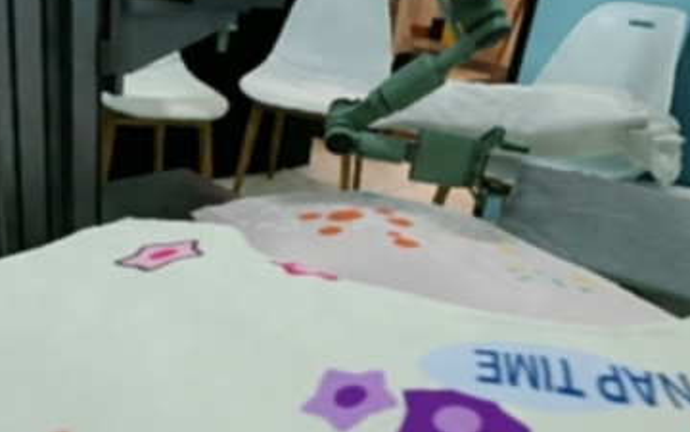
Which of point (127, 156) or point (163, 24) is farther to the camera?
point (127, 156)

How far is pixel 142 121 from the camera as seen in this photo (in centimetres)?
168.1

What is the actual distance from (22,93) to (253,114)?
132.7cm

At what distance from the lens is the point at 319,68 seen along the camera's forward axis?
2.344 metres

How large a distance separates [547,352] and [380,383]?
0.108 meters

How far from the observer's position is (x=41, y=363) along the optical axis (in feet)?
1.403

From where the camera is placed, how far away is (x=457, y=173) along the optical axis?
3.979ft

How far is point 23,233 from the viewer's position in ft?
2.739

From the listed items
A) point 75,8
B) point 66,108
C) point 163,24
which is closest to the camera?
point 75,8

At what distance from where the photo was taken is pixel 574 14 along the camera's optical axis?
6.303 ft

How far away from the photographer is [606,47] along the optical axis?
1.825m

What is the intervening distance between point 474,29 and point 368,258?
0.557 meters

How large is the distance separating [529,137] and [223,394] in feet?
3.877

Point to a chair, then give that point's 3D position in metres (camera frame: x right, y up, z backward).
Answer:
(332, 16), at (-0.049, 0.692, -2.333)

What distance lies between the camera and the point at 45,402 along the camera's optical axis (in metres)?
0.388

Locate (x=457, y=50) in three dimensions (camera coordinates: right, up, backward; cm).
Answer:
(17.4, 26.1, -108.3)

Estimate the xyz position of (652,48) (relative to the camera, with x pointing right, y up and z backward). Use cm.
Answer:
(73.9, 40.3, -170.8)

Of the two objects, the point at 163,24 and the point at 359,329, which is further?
the point at 163,24
